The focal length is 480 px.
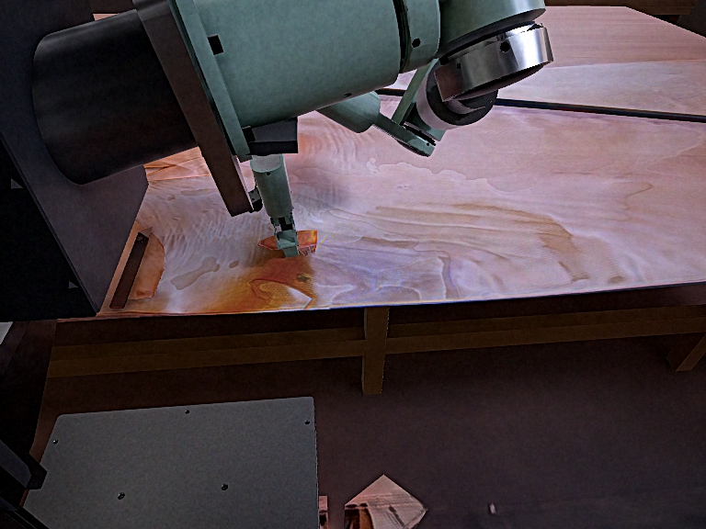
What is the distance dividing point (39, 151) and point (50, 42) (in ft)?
0.212

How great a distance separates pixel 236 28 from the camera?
0.932 feet

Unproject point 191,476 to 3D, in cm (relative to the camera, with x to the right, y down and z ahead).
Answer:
(-30.6, 40.1, 90.8)

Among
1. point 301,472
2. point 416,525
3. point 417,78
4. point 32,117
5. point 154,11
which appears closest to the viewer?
point 154,11

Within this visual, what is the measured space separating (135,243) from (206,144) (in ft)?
1.965

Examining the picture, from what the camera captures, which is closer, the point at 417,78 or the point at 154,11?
the point at 154,11

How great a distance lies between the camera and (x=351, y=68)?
1.025ft

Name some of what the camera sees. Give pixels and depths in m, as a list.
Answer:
- long round black rod [508,103]: 1.167 m
- reddish brown scrap [304,241]: 0.821 m
- dark rectangular bar [139,247]: 0.801 m

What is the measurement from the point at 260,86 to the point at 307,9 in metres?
0.053

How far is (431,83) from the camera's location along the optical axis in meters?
0.487

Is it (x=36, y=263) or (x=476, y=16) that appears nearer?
(x=36, y=263)

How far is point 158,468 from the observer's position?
917 millimetres

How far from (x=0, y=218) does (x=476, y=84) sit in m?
0.309

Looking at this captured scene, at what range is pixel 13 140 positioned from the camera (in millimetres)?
250

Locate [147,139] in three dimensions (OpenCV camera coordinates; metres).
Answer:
(-0.128, -0.078, 0.299)

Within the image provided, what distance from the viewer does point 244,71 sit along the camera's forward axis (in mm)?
291

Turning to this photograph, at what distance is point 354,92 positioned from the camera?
33.5 cm

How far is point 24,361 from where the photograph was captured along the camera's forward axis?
0.363 meters
